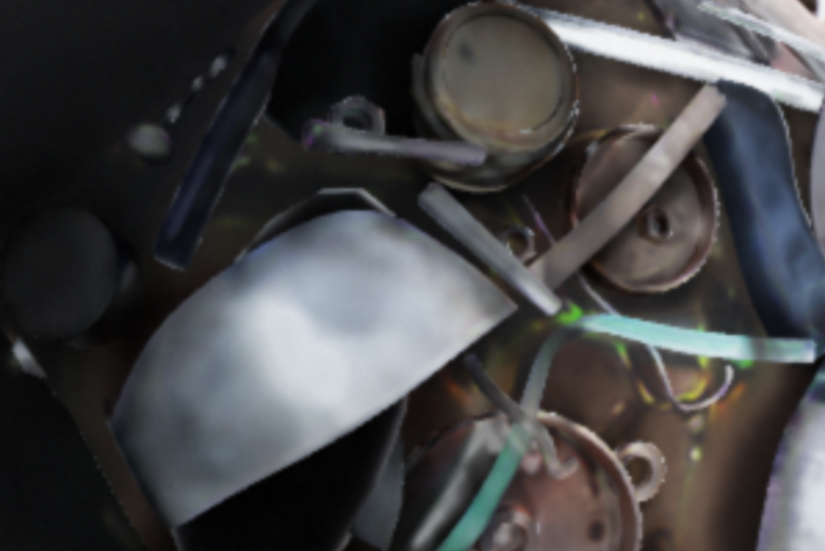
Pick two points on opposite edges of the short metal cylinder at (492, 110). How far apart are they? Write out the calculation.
Real size ≈ 4.5 cm
Edge pixels: (492, 0), (492, 191)
Size in pixels = 191 − 0 = 191 px
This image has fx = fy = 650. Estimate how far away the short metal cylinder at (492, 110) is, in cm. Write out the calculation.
Distance = focal length × real size / size in pixels = 650 × 4.5 / 191 = 15.3 cm
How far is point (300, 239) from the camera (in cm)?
10.9
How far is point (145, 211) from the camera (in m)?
0.150
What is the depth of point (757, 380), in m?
0.154
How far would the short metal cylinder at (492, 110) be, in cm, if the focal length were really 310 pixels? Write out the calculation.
Distance = focal length × real size / size in pixels = 310 × 4.5 / 191 = 7.3 cm
